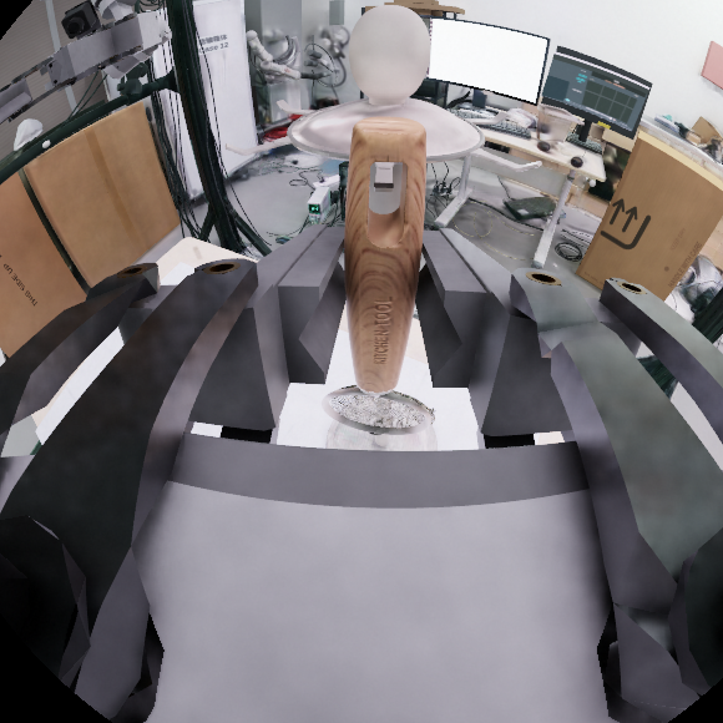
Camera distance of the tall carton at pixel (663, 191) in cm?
85.8
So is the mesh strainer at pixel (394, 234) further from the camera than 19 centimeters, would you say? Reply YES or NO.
NO
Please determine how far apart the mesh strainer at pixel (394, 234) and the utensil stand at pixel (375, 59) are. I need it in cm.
7.0
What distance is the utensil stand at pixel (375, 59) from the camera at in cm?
8.0
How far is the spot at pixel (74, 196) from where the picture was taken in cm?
110.0
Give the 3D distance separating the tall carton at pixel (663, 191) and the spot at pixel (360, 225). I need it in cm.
164.4
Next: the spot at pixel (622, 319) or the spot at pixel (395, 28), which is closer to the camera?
spot at pixel (622, 319)
